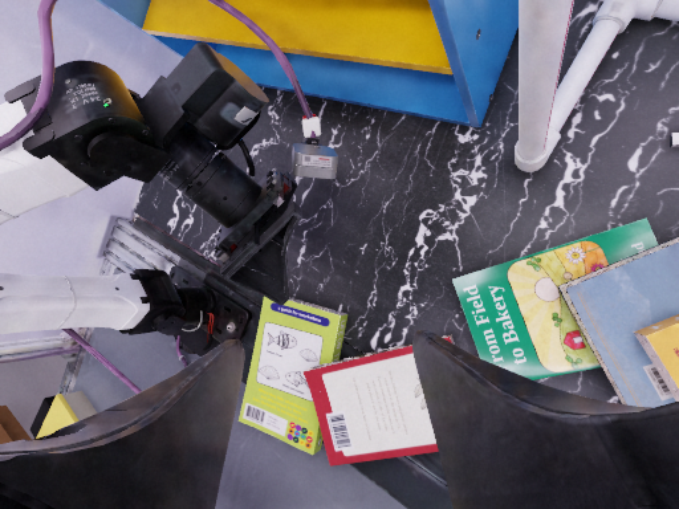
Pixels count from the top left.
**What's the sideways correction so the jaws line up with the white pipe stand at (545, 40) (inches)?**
right 4.9 in

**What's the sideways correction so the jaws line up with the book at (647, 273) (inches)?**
right 11.8 in

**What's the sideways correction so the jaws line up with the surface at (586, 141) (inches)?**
right 11.8 in

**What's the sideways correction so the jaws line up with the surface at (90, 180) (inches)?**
left 7.1 in

